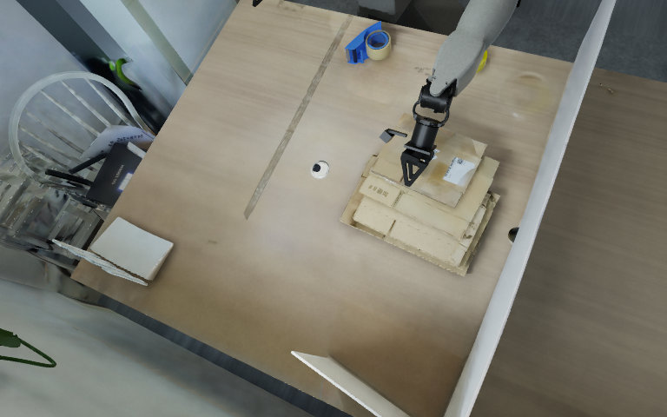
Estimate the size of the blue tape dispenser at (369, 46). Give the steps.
Actual size ≈ 16.3 cm
Edge pixels: (346, 60), (389, 34)
Apparent size = √((389 − 346)² + (60 − 34)²) = 50 px
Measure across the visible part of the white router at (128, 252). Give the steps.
Actual size ≈ 13.3 cm
Edge pixels: (121, 267), (140, 228)
Apparent size = √((140 − 121)² + (267 − 228)²) = 43 px
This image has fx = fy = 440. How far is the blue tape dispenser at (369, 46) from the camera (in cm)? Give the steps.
Depth = focal length × actual size ÷ apparent size = 440 × 16.3 ÷ 50 = 143.4 cm
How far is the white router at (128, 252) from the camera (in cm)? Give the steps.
Depth = focal length × actual size ÷ apparent size = 440 × 13.3 ÷ 43 = 136.1 cm
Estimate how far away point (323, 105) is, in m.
1.457
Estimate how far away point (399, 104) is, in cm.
141.3
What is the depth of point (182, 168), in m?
1.456
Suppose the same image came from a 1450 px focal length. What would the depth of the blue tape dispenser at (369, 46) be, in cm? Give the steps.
Depth = focal length × actual size ÷ apparent size = 1450 × 16.3 ÷ 50 = 472.7 cm
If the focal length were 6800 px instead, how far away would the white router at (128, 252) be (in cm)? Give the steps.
Depth = focal length × actual size ÷ apparent size = 6800 × 13.3 ÷ 43 = 2103.3 cm
